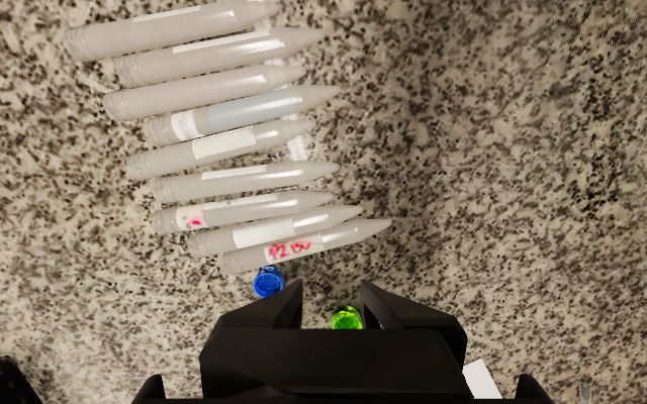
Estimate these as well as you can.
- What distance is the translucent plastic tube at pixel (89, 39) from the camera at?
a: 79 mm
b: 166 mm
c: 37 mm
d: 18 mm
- b
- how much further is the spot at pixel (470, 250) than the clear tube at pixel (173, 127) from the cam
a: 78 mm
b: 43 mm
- b
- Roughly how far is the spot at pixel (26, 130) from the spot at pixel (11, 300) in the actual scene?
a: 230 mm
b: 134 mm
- b
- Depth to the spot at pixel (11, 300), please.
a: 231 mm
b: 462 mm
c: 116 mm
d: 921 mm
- a
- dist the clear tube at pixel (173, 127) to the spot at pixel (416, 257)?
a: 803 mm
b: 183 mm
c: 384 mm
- b
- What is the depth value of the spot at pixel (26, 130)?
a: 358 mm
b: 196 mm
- b
